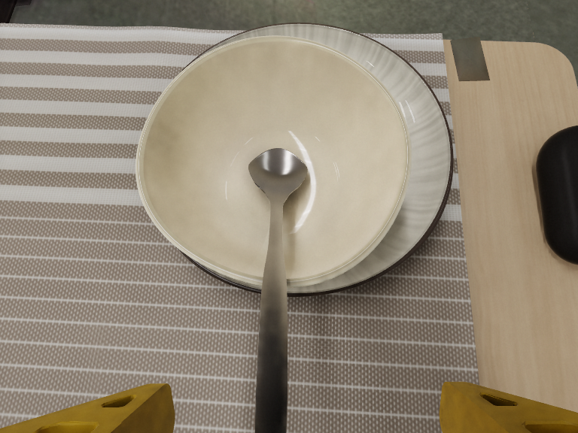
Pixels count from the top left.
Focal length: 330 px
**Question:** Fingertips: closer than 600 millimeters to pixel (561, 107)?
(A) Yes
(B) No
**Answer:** (A) Yes

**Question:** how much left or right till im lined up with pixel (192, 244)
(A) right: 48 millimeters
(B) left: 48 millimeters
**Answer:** (B) left: 48 millimeters

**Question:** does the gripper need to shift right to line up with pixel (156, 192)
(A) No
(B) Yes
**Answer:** (A) No

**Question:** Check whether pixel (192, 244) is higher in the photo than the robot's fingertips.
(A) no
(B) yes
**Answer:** (B) yes

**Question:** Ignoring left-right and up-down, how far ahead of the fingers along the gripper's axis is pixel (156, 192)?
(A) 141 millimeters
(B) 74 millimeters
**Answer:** (B) 74 millimeters

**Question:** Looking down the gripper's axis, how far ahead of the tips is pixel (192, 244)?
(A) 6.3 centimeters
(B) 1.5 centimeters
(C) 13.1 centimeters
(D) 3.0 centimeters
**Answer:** (A) 6.3 centimeters

